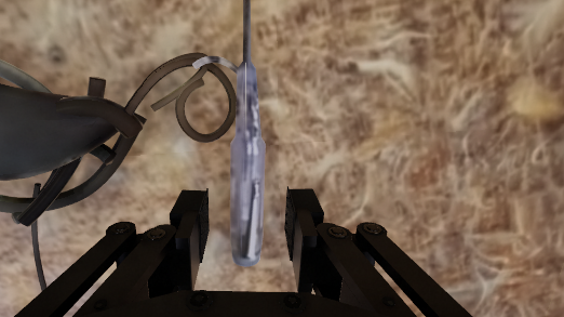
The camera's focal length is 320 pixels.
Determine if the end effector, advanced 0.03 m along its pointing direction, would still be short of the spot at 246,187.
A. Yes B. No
B
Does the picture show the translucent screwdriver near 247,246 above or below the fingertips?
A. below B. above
A
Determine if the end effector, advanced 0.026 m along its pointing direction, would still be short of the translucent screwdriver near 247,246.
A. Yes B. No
B
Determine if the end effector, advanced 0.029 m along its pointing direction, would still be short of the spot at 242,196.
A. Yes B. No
B
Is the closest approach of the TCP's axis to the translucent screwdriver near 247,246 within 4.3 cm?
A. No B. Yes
B
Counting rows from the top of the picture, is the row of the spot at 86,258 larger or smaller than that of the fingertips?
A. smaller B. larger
B
